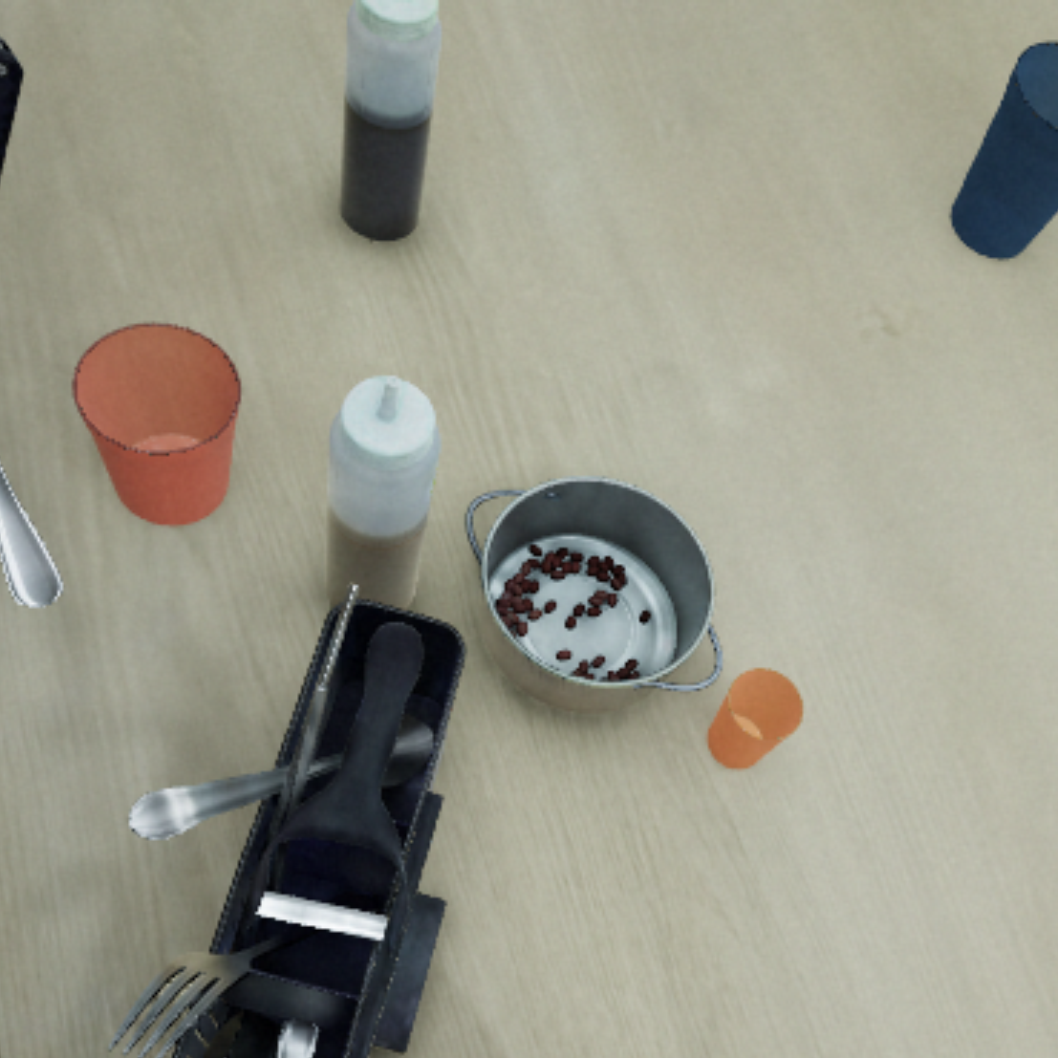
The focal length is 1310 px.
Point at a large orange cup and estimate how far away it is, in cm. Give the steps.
Pixel: (141, 425)
Endpoints: (128, 327), (212, 510)
Apparent size = √((212 − 128)² + (510 − 327)²) = 201 px
Actual size ≈ 9.7 cm
Depth = focal length × actual size / apparent size = 1310 × 9.7 / 201 = 63.2 cm
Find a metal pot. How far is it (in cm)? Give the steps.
Pixel: (603, 511)
Endpoints: (578, 476), (612, 710)
Apparent size = √((612 − 578)² + (710 − 476)²) = 236 px
Actual size ≈ 12.5 cm
Depth = focal length × actual size / apparent size = 1310 × 12.5 / 236 = 69.4 cm
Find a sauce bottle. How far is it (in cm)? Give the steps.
Pixel: (394, 113)
Endpoints: (344, 119), (429, 124)
Apparent size = √((429 − 344)² + (124 − 119)²) = 85 px
Actual size ≈ 4.6 cm
Depth = focal length × actual size / apparent size = 1310 × 4.6 / 85 = 70.9 cm
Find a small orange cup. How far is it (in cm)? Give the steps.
Pixel: (764, 718)
Endpoints: (713, 756), (790, 679)
Apparent size = √((790 − 713)² + (756 − 679)²) = 109 px
Actual size ≈ 5.9 cm
Depth = focal length × actual size / apparent size = 1310 × 5.9 / 109 = 70.9 cm
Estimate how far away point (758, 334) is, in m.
0.828
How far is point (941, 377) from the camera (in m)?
0.851
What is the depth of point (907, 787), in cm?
72.1
